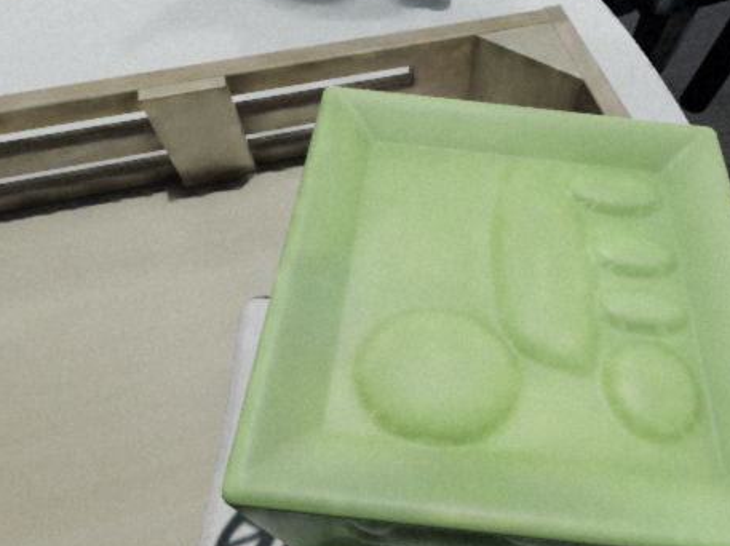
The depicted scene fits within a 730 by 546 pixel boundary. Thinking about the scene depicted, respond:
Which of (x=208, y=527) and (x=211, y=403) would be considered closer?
(x=208, y=527)

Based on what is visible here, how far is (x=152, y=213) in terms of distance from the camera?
0.23 metres

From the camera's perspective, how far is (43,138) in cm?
21.3

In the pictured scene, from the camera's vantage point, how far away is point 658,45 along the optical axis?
38.2 centimetres

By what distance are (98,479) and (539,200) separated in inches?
6.70

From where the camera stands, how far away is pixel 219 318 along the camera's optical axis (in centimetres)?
20.2

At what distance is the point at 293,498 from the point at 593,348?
0.03 m

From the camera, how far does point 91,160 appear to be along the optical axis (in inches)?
8.61

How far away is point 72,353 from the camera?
0.20 metres

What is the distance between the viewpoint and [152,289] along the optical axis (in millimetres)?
209

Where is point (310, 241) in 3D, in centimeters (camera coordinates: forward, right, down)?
(6.0, -0.5, -0.3)

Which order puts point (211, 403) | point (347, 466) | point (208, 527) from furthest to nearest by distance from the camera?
point (211, 403) → point (208, 527) → point (347, 466)

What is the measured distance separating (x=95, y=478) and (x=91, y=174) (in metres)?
0.12

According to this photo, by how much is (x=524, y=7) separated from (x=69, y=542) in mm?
312

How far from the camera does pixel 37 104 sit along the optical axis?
19.4cm

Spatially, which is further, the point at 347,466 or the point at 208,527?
the point at 208,527

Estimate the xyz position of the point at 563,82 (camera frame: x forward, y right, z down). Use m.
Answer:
(0.193, 0.074, -0.070)
